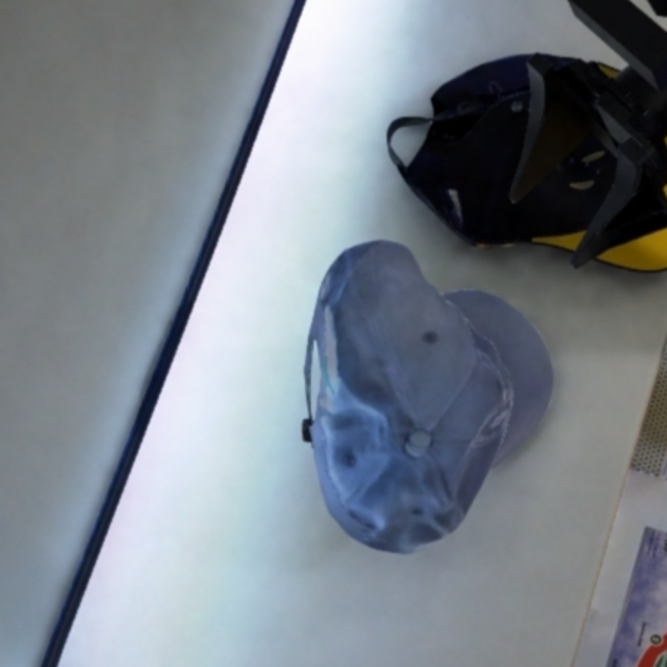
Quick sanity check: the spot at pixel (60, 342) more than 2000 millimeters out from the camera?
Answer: No
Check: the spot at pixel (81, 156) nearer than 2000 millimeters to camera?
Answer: Yes
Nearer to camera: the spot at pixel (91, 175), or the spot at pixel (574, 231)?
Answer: spot at pixel (91, 175)
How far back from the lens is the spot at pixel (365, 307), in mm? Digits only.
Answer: 808
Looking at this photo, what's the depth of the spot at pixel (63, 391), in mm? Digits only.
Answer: 855
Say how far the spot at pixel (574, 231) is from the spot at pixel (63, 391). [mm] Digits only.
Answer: 450
